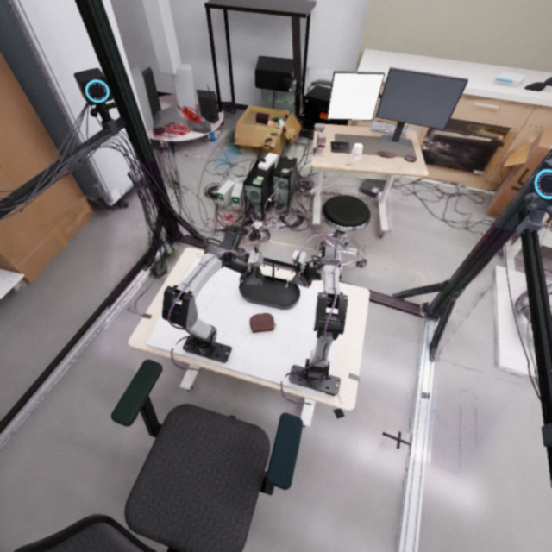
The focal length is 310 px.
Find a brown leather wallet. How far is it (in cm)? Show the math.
Position in the image: (263, 324)
Opposite edges: (249, 324), (274, 321)
Size in pixels = √((274 − 249)² + (324 − 321)²) = 25 px
Actual size ≈ 11.1 cm
Distance = focal length × actual size / size in pixels = 310 × 11.1 / 25 = 137.6 cm
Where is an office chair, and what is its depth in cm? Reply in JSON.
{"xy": [217, 504], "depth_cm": 116.3}
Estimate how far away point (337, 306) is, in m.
0.97
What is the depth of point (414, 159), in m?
2.18
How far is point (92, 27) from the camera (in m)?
1.44
